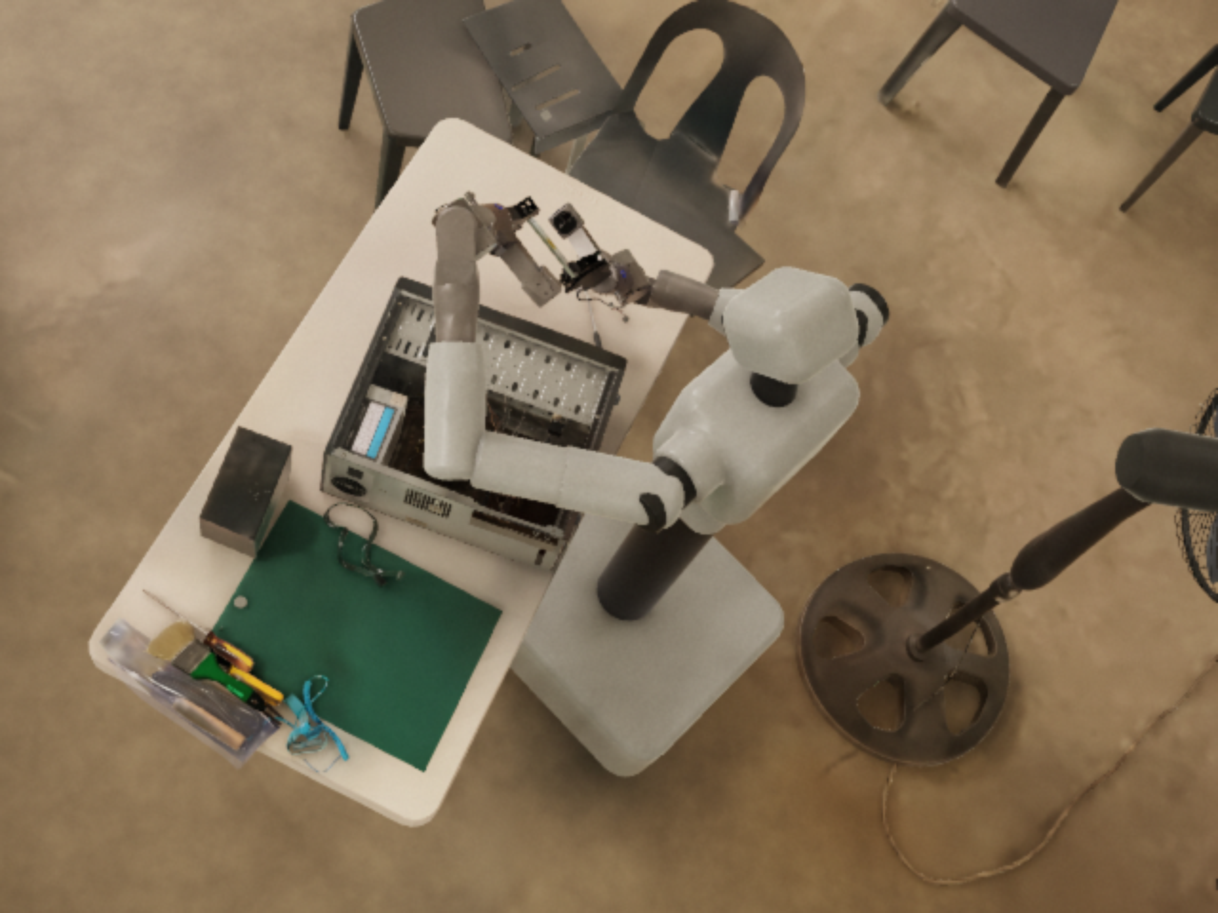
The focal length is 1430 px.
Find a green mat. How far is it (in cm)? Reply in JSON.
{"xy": [353, 638], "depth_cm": 234.0}
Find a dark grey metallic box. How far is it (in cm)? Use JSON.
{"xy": [257, 484], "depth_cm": 228.5}
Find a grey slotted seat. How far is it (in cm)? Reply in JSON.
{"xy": [579, 116], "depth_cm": 322.9}
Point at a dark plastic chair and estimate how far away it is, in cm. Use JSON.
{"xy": [609, 166], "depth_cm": 319.1}
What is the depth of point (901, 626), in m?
3.32
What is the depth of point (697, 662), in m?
2.97
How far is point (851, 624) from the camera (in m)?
3.31
